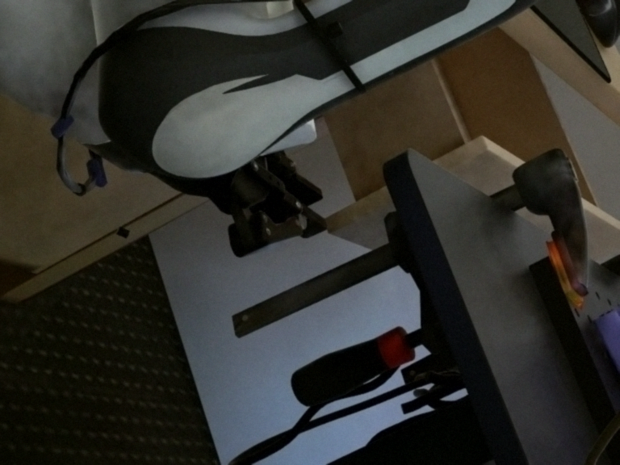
Q1. Work out how far the spot at (408, 228) is from the camera's viewpoint. Reply in plain English.
A1. It's about 0.798 m away.

Q2. Which is nearer to the camera, would you say: the spot at (107, 111) or the spot at (572, 202)? Reply in plain English.
A2. Looks like the spot at (107, 111).

Q3. Is the spot at (103, 446) more in the foreground than the spot at (48, 69)? (Y/N)
A3. N.

